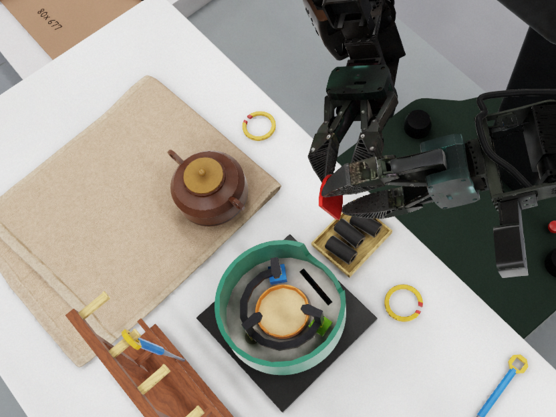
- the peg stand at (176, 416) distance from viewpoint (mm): 922
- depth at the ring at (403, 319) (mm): 950
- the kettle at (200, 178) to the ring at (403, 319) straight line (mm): 368
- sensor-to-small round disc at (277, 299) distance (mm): 932
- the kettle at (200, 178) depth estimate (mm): 996
